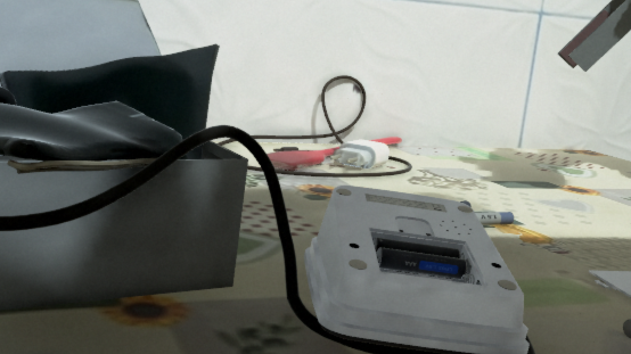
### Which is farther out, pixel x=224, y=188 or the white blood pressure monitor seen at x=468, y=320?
Pixel x=224, y=188.

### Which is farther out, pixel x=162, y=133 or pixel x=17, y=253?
Pixel x=162, y=133.

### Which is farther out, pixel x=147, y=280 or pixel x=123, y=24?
Pixel x=123, y=24.

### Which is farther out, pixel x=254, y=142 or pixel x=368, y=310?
Pixel x=254, y=142.

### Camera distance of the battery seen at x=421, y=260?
About 35 centimetres.

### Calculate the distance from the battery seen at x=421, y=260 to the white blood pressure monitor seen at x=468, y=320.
About 4 centimetres.

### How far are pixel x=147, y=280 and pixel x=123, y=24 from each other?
About 22 centimetres.

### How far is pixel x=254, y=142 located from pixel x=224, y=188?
About 3 centimetres.

